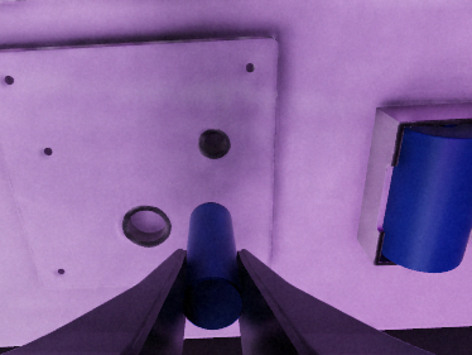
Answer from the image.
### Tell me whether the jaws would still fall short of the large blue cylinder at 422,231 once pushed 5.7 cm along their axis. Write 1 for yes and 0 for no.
0

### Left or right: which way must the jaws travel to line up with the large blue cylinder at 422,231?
Right.

